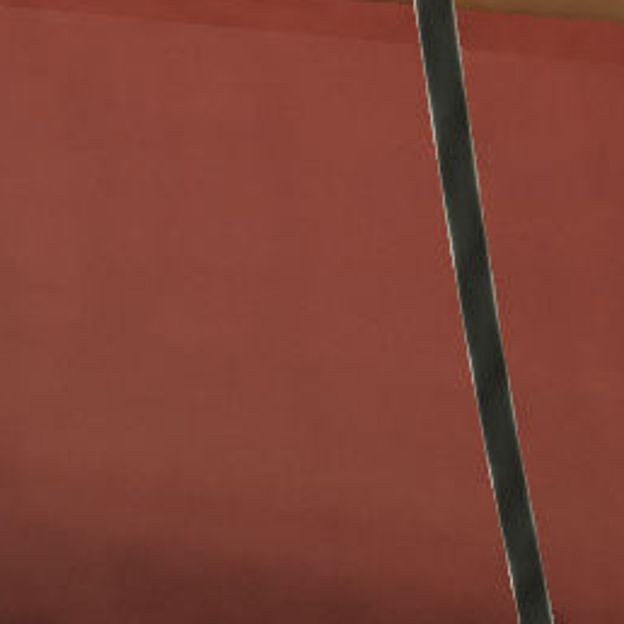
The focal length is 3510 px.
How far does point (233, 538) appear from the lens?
31.44 inches

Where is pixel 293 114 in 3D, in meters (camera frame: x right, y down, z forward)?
(-0.004, -0.038, 0.678)

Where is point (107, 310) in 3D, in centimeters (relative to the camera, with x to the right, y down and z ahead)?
(-4.4, 0.0, 75.1)

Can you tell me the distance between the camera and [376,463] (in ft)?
2.47

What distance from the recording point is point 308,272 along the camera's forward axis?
28.08 inches

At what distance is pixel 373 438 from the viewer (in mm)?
748

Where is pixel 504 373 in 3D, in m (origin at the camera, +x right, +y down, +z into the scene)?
(0.031, 0.010, 0.560)

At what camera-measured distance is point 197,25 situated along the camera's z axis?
0.67 meters

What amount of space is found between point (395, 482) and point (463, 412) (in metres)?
0.04

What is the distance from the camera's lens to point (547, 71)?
0.64 meters

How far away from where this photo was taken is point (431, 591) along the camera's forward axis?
2.568 feet

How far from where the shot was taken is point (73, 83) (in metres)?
0.70

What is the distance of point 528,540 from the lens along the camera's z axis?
58.2cm
